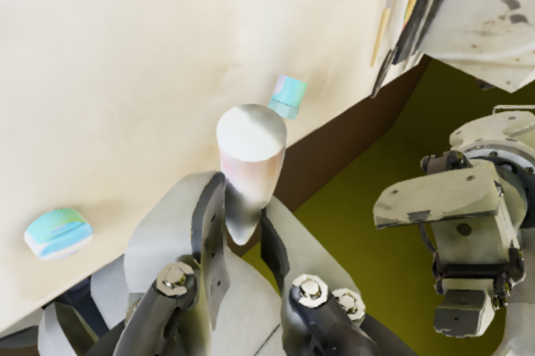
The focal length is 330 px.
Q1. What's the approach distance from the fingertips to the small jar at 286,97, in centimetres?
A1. Roughly 15.9 cm ahead of the tips.

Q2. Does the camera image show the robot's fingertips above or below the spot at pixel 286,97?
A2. In the camera image, the robot's fingertips are below the spot at pixel 286,97.

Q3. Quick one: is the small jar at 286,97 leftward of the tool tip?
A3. Nope

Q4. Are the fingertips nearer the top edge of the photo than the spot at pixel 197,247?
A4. Yep.

